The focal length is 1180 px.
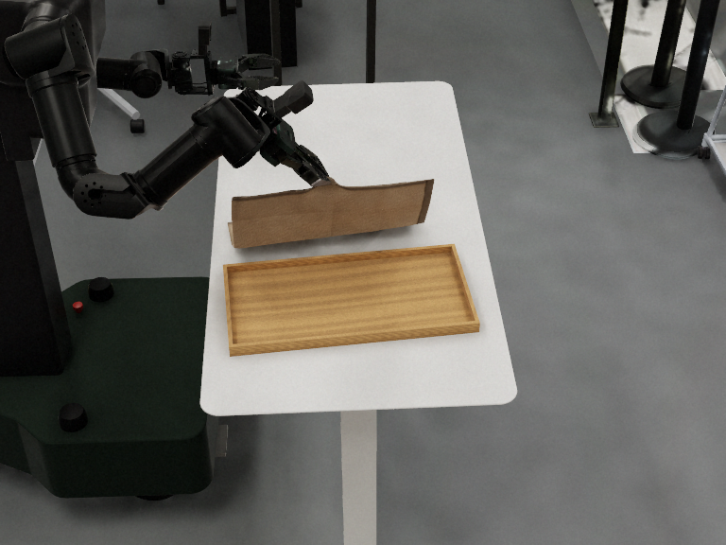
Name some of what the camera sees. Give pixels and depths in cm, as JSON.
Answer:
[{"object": "wooden tray", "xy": [246, 349], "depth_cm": 231.7}, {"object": "tan towel", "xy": [323, 212], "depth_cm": 247.0}]

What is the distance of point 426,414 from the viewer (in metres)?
3.30

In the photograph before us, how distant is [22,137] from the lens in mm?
2477

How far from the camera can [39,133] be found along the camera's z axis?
2.48 metres

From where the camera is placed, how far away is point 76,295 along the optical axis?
3.17 m

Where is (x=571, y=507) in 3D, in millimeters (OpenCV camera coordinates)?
(537, 605, 3043)

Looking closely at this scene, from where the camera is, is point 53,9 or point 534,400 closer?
point 53,9

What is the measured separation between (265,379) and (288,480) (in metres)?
0.90

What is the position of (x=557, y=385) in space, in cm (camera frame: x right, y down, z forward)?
(55.8, 32.4, 339.3)

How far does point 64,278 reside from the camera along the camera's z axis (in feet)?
12.31

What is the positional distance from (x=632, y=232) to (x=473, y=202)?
1413mm

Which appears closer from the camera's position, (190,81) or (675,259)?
(190,81)

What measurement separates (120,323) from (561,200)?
1.72m

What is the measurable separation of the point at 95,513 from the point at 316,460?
23.16 inches

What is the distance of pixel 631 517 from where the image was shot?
302.1cm

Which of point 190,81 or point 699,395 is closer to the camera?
point 190,81

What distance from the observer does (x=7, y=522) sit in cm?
299.1

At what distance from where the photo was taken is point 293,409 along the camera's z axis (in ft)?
7.25
